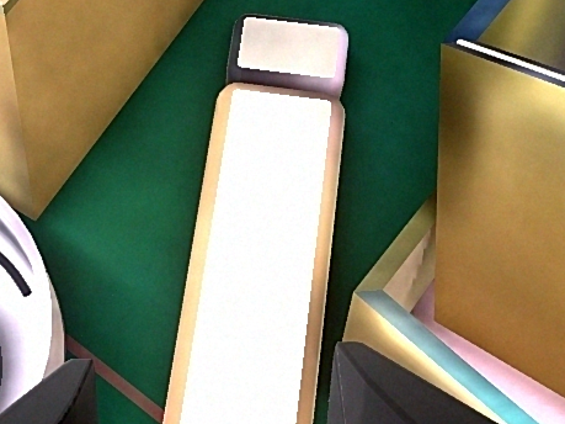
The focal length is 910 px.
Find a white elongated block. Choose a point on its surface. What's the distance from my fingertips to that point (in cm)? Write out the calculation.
Where the fingertips would meet: at (211, 399), depth ≈ 10.4 cm
White elongated block: at (264, 419), depth ≈ 15.0 cm
Forward = object depth - fingertip depth = 15.0 - 10.4 = 4.6 cm
Right of the fingertips ≈ 1.0 cm
Down from the fingertips ≈ 0.9 cm
Distance = √(forward² + right² + down²) = √(4.6² + 1.0² + 0.9²) = 4.8 cm
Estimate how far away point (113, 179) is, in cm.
18.0
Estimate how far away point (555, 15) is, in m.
0.124
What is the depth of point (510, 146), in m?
0.112
